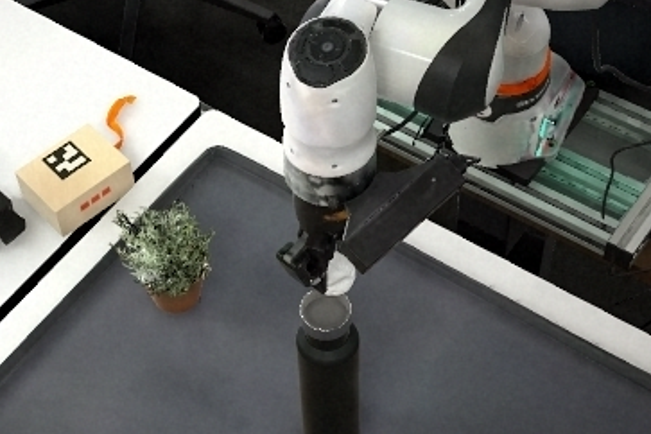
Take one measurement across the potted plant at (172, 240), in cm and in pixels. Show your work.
True size ≈ 10.9 cm
Edge pixels: (136, 277), (195, 218)
Size in pixels = sqrt((195 - 136)^2 + (277 - 218)^2) = 83 px
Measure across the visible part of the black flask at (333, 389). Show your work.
True size ≈ 7.0 cm
Edge pixels: (299, 389), (360, 389)
Size in pixels = 360 - 299 = 61 px
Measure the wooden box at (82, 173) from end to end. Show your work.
True size ≈ 15.1 cm
Edge pixels: (34, 208), (118, 149)
Size in pixels = sqrt((118 - 34)^2 + (208 - 149)^2) = 103 px
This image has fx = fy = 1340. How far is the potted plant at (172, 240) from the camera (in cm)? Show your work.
Depth = focal length * true size / size in pixels = 1340 * 10.9 / 83 = 176.0 cm
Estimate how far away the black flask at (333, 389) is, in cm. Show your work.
Depth = focal length * true size / size in pixels = 1340 * 7.0 / 61 = 153.8 cm
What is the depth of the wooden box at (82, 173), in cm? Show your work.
Depth = focal length * true size / size in pixels = 1340 * 15.1 / 103 = 196.4 cm
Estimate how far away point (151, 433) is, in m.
1.72
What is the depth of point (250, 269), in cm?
185.0
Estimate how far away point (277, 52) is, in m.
3.13
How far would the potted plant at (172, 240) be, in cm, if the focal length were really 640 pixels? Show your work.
Depth = focal length * true size / size in pixels = 640 * 10.9 / 83 = 84.0 cm
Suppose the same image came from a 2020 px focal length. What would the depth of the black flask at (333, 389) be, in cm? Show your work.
Depth = focal length * true size / size in pixels = 2020 * 7.0 / 61 = 231.8 cm
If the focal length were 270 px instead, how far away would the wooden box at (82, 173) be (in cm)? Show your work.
Depth = focal length * true size / size in pixels = 270 * 15.1 / 103 = 39.6 cm
